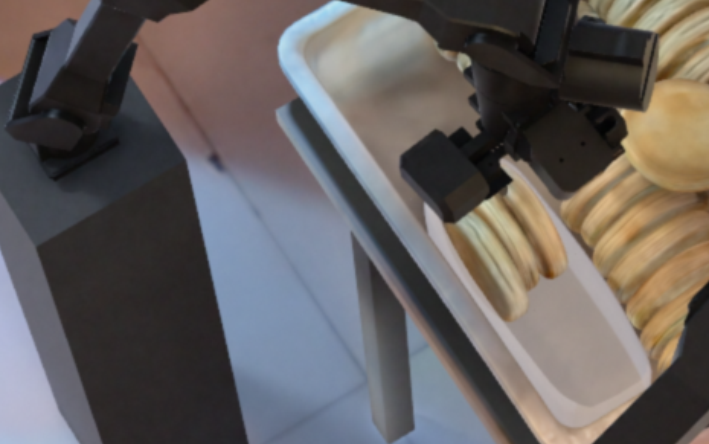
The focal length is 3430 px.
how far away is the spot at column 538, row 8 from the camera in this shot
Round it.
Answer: 8 feet
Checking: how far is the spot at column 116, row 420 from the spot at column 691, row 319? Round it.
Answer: 3 feet
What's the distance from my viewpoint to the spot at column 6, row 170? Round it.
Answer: 9 feet
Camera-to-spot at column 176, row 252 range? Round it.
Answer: 9 feet
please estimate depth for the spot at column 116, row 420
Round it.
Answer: 10 feet
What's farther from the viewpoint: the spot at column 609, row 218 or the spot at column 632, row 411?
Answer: the spot at column 609, row 218
